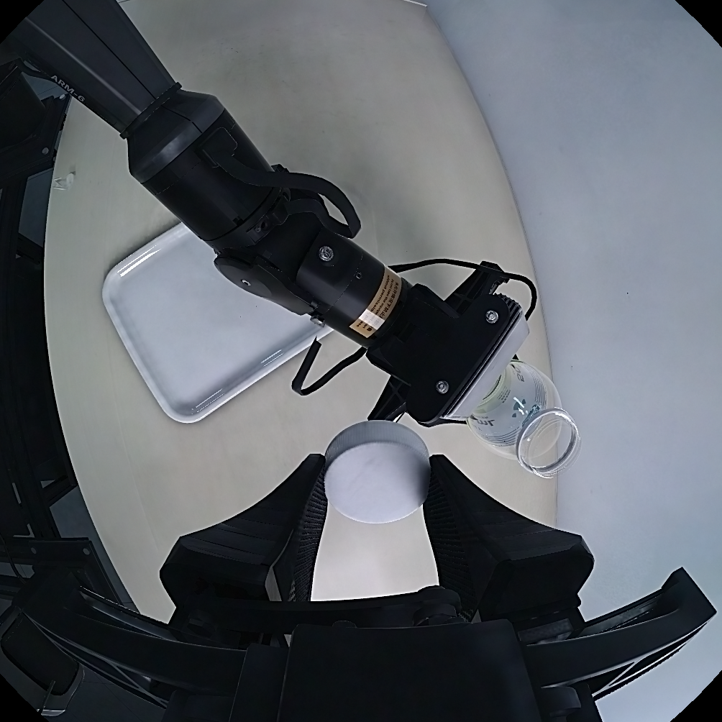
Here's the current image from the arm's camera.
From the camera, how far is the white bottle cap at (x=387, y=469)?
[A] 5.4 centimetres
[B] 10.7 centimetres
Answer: B
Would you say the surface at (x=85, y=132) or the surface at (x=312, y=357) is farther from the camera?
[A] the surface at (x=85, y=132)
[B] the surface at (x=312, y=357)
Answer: A
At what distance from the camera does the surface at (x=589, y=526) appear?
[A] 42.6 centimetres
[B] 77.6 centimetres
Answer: A
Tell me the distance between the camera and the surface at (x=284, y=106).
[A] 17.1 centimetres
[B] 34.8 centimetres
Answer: B
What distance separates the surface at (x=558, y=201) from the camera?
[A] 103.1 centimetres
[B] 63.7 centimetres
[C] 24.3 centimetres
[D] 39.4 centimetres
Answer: D
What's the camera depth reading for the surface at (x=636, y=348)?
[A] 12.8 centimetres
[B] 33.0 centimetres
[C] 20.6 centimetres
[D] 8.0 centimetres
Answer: B
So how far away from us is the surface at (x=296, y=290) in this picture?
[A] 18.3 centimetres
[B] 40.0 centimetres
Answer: A
